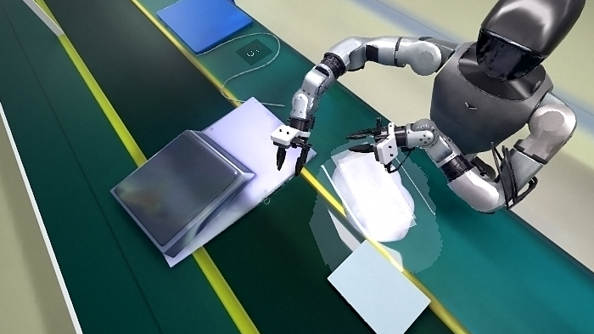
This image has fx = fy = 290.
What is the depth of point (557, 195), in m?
1.54
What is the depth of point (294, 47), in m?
2.31
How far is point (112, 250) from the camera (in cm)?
80.9
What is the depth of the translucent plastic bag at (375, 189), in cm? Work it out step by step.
Real size ≈ 11.9 cm
Edges: (356, 199), (394, 180)
Size in pixels = √((394 − 356)² + (199 − 180)²) = 42 px
Depth = focal length × real size ÷ size in pixels = 290 × 11.9 ÷ 42 = 82.2 cm
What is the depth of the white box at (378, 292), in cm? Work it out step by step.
Real size ≈ 14.0 cm
Edges: (358, 313), (400, 271)
Size in pixels = √((400 − 358)² + (313 − 271)²) = 59 px
Depth = focal length × real size ÷ size in pixels = 290 × 14.0 ÷ 59 = 68.8 cm
